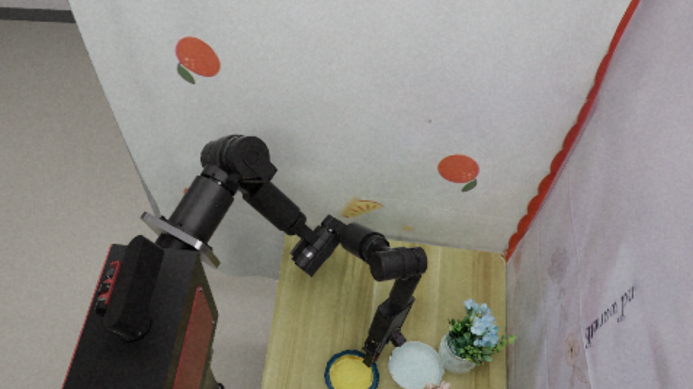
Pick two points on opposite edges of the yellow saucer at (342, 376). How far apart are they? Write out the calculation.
Real span ≈ 10.9 cm
Edge pixels: (329, 375), (373, 375)
Span in pixels = 373 − 329 = 44 px
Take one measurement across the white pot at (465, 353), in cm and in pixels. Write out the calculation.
Real span ≈ 16.4 cm
Edge pixels: (438, 353), (495, 320)
Span in pixels = √((495 − 438)² + (353 − 320)²) = 66 px
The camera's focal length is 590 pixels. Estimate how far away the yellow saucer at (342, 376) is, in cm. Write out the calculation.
Depth = focal length × real span / span in pixels = 590 × 10.9 / 44 = 146.2 cm
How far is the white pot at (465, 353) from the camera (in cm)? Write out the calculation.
Depth = focal length × real span / span in pixels = 590 × 16.4 / 66 = 146.6 cm
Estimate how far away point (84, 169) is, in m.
2.884
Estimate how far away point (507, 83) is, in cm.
116.3
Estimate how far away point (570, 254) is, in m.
1.188
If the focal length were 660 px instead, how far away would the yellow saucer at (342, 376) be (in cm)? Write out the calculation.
Depth = focal length × real span / span in pixels = 660 × 10.9 / 44 = 163.5 cm
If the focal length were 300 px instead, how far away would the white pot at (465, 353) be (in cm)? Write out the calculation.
Depth = focal length × real span / span in pixels = 300 × 16.4 / 66 = 74.5 cm
